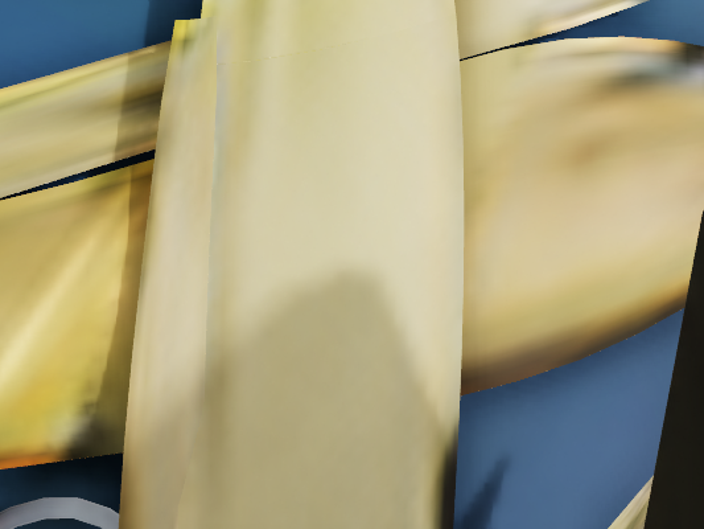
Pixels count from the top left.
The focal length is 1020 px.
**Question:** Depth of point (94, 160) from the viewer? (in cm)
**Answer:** That's 11.1 centimetres.

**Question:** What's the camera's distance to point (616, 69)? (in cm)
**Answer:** Depth: 11.3 centimetres.

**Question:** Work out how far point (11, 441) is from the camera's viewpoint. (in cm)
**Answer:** Estimated at 10.0 centimetres.

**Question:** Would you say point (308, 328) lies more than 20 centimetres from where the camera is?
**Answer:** no

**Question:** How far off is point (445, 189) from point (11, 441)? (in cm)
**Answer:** Just about 5.0 centimetres.

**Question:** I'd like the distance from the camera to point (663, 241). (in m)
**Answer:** Depth: 0.107 metres.

